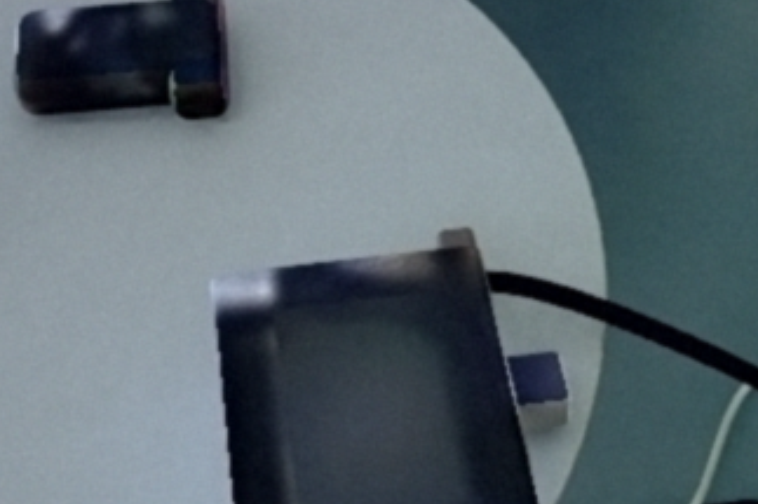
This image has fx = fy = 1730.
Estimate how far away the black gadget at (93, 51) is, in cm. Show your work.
True size ≈ 8.8 cm
Opposite edges: (14, 51), (227, 51)
Apparent size = 227 - 14 = 213 px
Distance = focal length * true size / apparent size = 1730 * 8.8 / 213 = 71.5 cm
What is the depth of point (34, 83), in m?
0.706
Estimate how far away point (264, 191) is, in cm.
69.1
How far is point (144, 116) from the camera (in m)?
0.723
